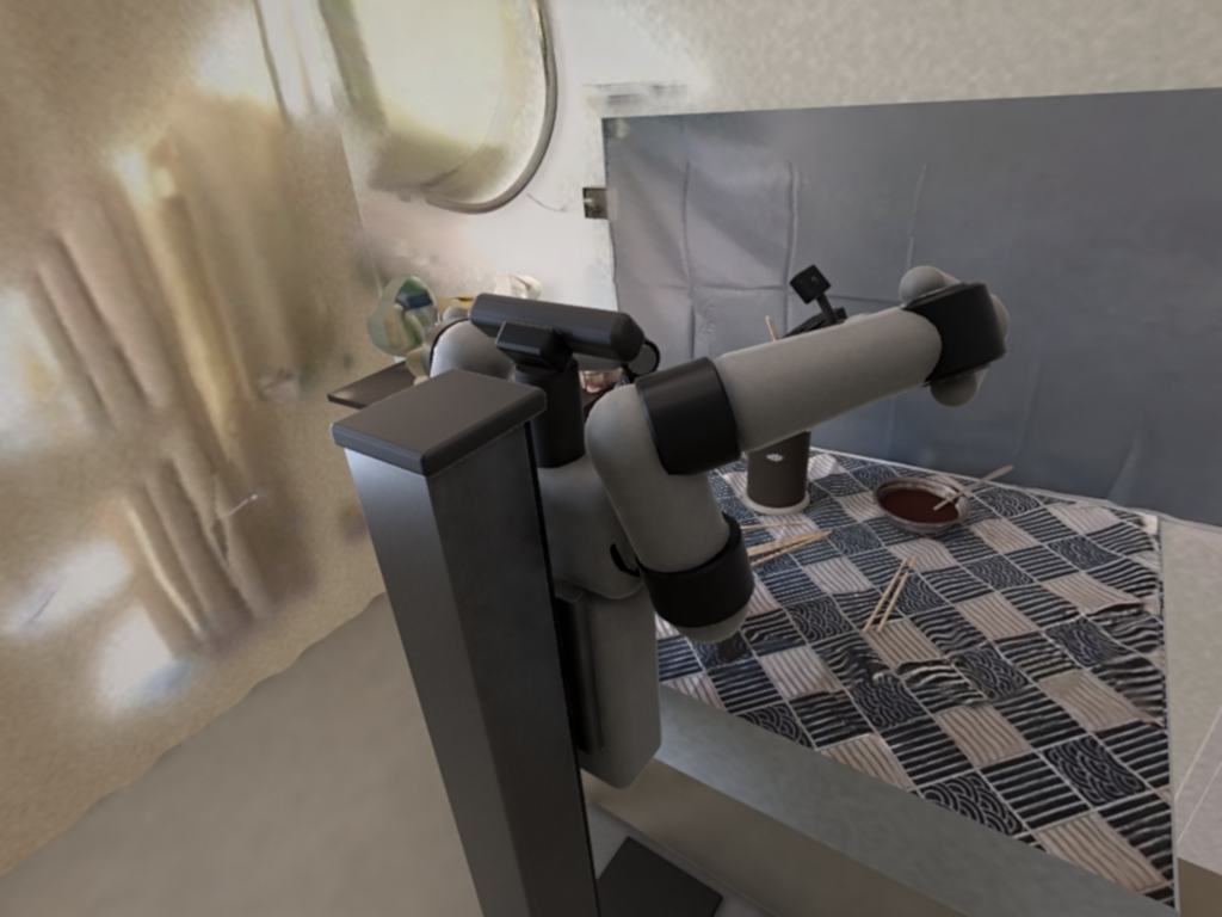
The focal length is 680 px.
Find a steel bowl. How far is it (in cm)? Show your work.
Pixel: (902, 497)
Edges: (875, 504), (971, 504)
Apparent size = 971 - 875 = 96 px
Actual size ≈ 15.3 cm
Depth = focal length × actual size / apparent size = 680 × 15.3 / 96 = 108.4 cm
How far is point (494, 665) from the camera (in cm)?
57.3
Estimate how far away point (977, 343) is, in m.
0.520
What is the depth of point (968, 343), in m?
0.520
